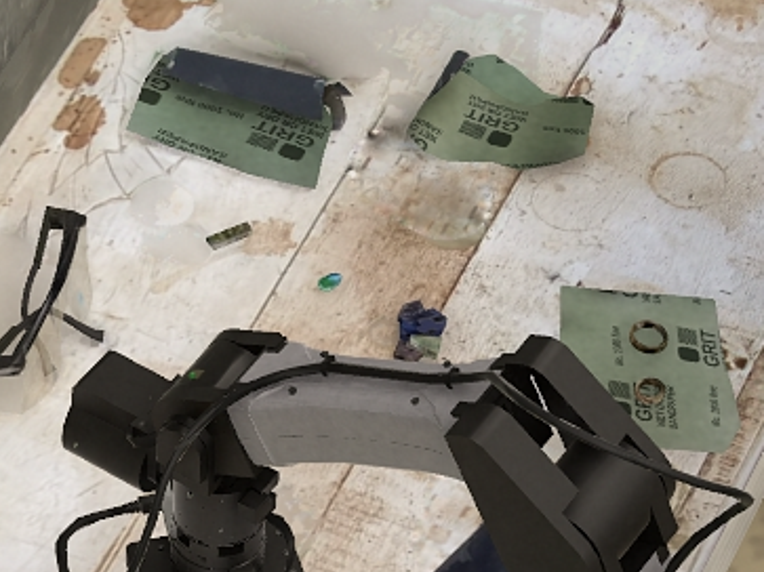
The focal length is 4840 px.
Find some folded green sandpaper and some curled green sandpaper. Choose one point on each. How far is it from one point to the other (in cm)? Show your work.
Folded green sandpaper: at (268, 137), depth ≈ 341.1 cm
Curled green sandpaper: at (457, 106), depth ≈ 341.0 cm
Offset in the image plane ≈ 13.5 cm
Depth offset = 341.1 − 341.0 = 0.1 cm
Total distance = √(offset in the image plane² + depth offset²) = √(13.5² + 0.1²) = 13.5 cm
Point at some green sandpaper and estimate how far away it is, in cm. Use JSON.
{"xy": [510, 87], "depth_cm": 343.9}
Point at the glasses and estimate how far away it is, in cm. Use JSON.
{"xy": [43, 327], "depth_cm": 323.8}
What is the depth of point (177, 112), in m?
3.427
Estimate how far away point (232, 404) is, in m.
2.813
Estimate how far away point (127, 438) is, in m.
2.921
